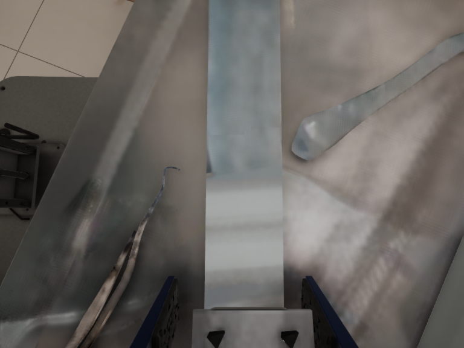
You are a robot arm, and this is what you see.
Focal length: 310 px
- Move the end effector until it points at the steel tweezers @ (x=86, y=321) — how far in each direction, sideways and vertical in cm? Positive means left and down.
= [9.4, 1.9]
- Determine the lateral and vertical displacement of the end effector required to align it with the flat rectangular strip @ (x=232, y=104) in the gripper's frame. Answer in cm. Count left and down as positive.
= [0.4, -11.3]
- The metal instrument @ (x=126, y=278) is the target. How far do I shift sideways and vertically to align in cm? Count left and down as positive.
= [7.0, -0.5]
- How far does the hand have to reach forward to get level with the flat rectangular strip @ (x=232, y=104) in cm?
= 4.4
